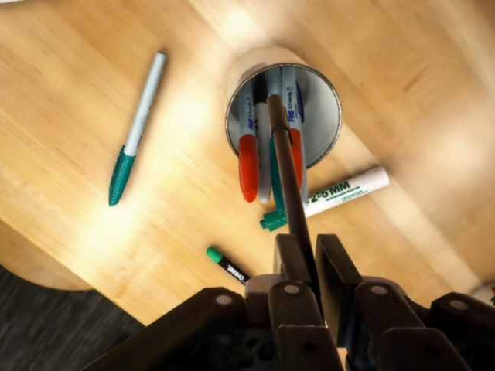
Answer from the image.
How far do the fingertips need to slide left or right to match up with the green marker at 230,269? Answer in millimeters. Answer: 22 mm left
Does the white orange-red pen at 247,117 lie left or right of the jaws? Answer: Left
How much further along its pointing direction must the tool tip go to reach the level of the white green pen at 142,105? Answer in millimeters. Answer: 221 mm
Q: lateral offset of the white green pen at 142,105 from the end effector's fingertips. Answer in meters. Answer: 0.094 m left
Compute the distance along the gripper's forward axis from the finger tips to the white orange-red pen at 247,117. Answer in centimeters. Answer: 16.1 cm
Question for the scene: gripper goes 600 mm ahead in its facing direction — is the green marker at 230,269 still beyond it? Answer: No
